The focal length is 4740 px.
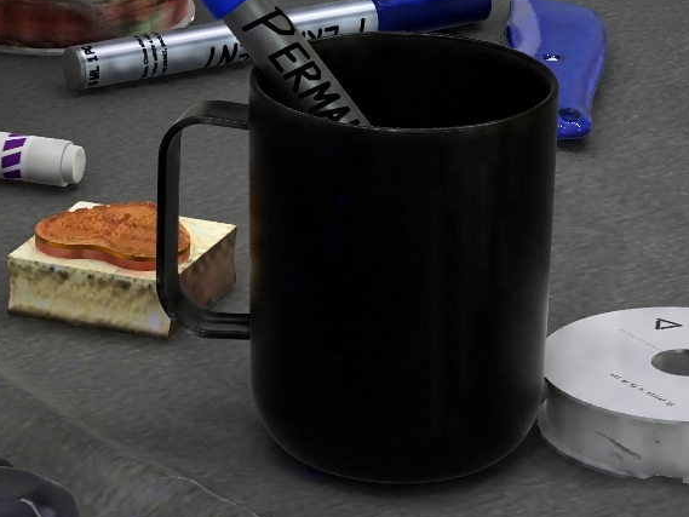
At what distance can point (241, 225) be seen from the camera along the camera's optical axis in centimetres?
145.8

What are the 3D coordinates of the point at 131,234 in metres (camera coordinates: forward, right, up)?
(1.380, -0.062, 0.007)

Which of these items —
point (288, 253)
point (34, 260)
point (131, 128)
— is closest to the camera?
point (288, 253)

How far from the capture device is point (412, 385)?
125.2 cm

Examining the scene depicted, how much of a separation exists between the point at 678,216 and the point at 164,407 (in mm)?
224

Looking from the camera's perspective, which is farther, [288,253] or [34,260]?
[34,260]

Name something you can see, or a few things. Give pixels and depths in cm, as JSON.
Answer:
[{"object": "black cup", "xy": [446, 217], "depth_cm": 123.6}, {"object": "marker", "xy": [262, 30], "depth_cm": 126.4}, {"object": "white ribbon spool", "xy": [681, 386], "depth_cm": 129.2}]

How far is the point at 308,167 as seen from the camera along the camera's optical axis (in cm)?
123.8

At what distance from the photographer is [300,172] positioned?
1240 mm

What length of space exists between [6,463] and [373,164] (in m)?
0.130

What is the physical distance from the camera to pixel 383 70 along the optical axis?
1303 mm

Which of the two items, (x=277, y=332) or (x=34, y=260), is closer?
(x=277, y=332)

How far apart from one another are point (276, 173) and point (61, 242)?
0.143m

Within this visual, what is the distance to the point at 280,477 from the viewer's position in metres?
1.279

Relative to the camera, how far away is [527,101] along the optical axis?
4.218ft

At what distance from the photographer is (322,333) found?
1253 mm

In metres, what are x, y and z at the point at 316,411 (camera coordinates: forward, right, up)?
(1.262, -0.007, -0.041)

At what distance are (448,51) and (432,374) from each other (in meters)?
0.100
